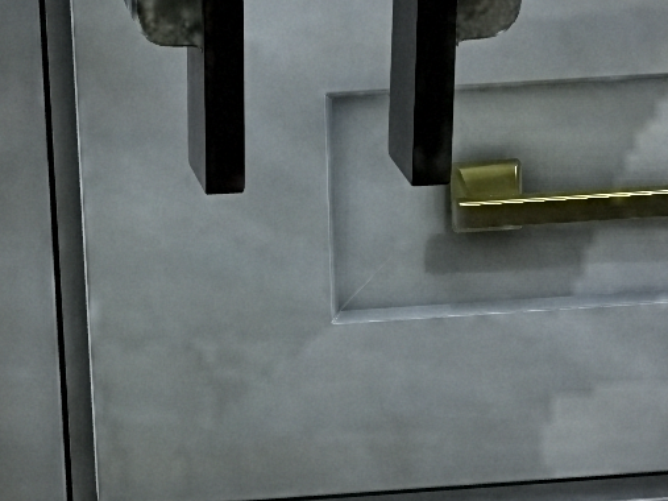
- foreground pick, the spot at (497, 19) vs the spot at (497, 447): the spot at (497, 19)
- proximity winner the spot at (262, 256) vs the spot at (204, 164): the spot at (204, 164)
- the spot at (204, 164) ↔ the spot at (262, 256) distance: 40 centimetres
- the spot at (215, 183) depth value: 56 centimetres
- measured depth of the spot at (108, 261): 95 centimetres
